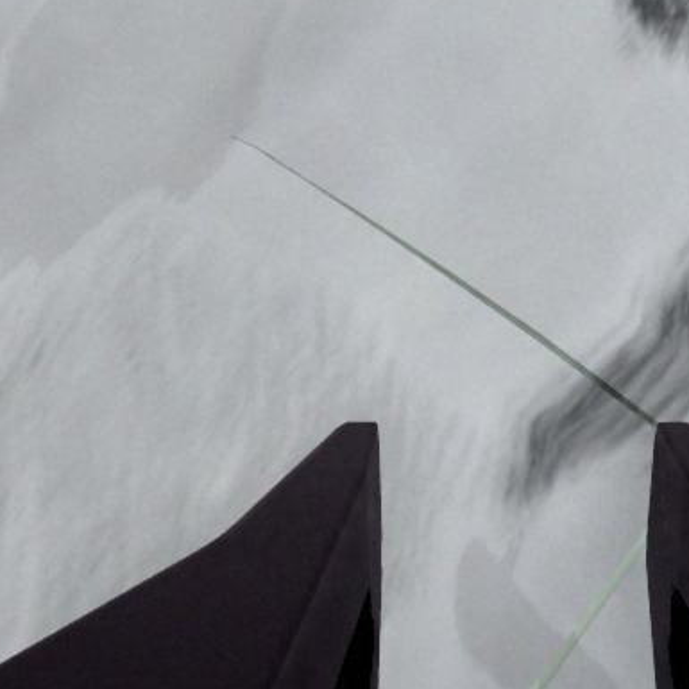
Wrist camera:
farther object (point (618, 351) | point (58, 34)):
point (58, 34)
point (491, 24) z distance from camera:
0.22 metres
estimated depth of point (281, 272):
0.21 metres
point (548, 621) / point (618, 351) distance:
0.03 metres
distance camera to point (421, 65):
0.22 metres
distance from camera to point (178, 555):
0.20 metres
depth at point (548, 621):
0.19 metres
